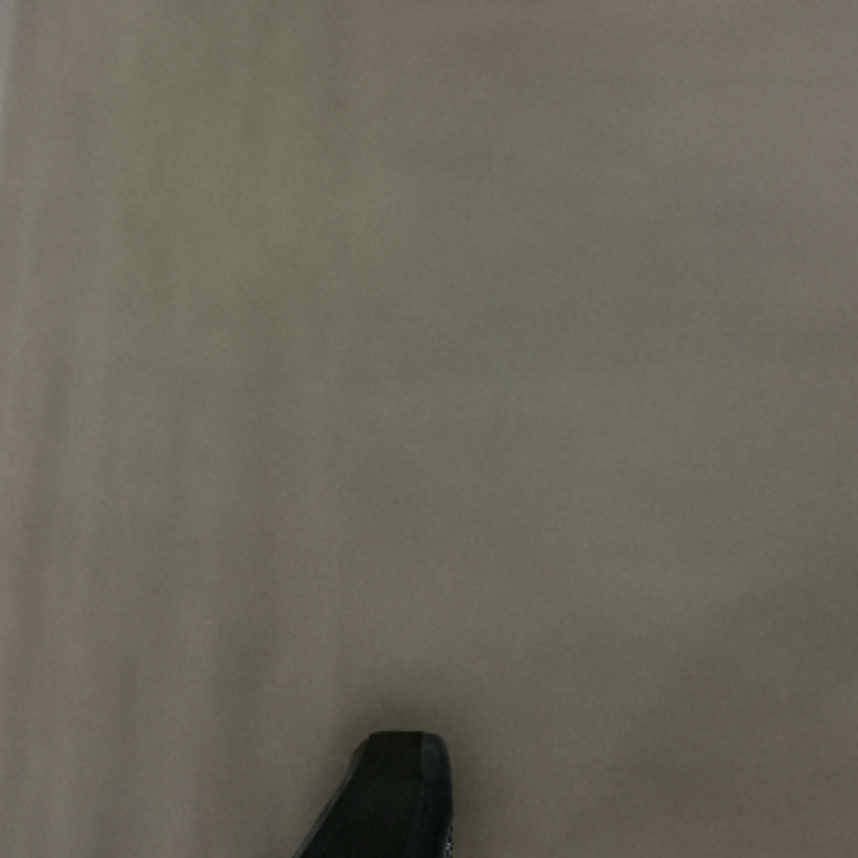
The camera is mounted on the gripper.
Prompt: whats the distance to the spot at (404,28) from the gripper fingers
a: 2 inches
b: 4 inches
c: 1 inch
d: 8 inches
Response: b

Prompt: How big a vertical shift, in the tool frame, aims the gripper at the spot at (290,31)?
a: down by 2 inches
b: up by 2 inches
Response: b

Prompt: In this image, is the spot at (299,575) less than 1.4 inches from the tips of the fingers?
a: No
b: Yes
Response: a

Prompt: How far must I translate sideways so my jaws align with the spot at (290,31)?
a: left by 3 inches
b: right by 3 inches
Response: a

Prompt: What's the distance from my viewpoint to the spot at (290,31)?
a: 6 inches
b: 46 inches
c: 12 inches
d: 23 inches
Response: a

